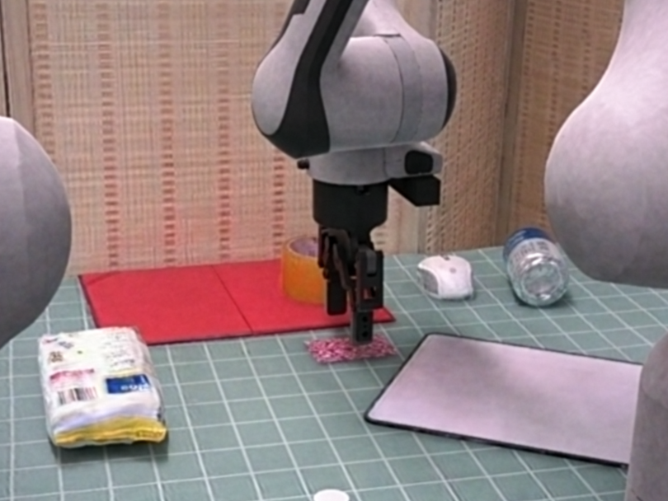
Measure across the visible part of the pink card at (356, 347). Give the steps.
Physical size ≈ 8.7 cm
Endpoints: (310, 352), (390, 344)
Size in pixels = √((390 - 310)² + (352 - 344)²) = 80 px
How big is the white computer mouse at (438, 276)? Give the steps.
Physical size ≈ 6.8 cm
Endpoints: (417, 276), (473, 276)
Size in pixels = 473 - 417 = 56 px
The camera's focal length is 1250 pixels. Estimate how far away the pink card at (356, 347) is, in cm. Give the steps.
Distance from the camera = focal length · physical size / size in pixels = 1250 · 8.7 / 80 = 135.9 cm
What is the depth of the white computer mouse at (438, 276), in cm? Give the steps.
Distance from the camera = focal length · physical size / size in pixels = 1250 · 6.8 / 56 = 151.8 cm
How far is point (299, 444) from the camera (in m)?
1.098
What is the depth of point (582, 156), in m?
0.620
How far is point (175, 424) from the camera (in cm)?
112.6
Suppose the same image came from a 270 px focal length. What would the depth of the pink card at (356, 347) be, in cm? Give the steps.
Distance from the camera = focal length · physical size / size in pixels = 270 · 8.7 / 80 = 29.4 cm
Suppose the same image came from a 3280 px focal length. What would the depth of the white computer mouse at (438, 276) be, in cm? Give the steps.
Distance from the camera = focal length · physical size / size in pixels = 3280 · 6.8 / 56 = 398.3 cm
